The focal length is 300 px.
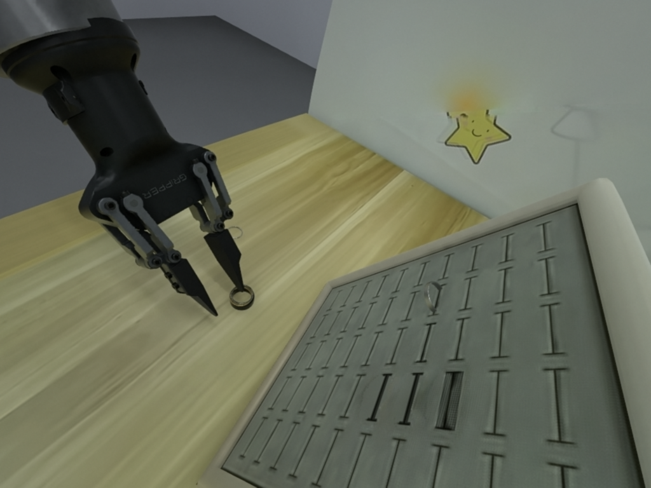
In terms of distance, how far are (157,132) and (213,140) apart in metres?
1.711

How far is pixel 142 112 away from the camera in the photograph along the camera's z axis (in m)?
0.185

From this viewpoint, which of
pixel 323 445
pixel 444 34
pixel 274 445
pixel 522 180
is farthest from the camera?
pixel 522 180

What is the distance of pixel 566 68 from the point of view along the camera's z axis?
1.190 ft

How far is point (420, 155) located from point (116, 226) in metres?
0.448

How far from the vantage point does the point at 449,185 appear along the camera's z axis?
1.646 feet

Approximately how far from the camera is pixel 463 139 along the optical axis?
1.508ft

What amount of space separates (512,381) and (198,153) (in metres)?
0.233

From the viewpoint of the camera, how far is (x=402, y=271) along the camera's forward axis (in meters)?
0.234

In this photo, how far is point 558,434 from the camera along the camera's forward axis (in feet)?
0.295

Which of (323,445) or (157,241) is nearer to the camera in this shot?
(323,445)

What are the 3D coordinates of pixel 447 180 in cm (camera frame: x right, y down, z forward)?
(20.2, -10.6, 50.0)

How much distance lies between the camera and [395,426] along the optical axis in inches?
5.12

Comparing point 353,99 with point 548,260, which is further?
point 353,99

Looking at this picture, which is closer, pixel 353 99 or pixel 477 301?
pixel 477 301

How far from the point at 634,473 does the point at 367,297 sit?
171mm

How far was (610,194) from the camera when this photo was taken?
0.487 feet

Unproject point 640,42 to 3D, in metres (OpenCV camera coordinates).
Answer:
(0.336, -0.215, 0.321)

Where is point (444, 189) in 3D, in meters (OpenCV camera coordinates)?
(0.201, -0.093, 0.510)

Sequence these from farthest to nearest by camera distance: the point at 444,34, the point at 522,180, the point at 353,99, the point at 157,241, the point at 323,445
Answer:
the point at 353,99 → the point at 522,180 → the point at 444,34 → the point at 157,241 → the point at 323,445

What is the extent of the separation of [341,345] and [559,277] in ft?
0.434

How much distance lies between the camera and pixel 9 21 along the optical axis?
13.9cm

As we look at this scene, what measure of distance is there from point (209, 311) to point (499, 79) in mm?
457
